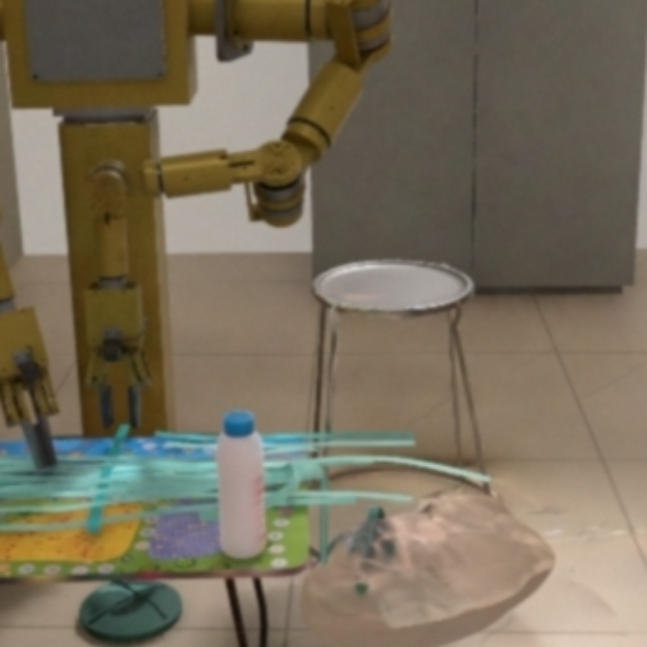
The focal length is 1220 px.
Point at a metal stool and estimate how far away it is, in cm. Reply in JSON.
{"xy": [390, 296], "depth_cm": 209.2}
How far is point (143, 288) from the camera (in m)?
2.19
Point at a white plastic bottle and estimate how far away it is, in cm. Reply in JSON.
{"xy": [241, 454], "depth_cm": 153.5}
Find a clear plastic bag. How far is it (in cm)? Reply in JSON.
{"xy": [420, 555], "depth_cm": 186.4}
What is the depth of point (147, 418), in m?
2.26
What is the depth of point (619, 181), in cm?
332.8
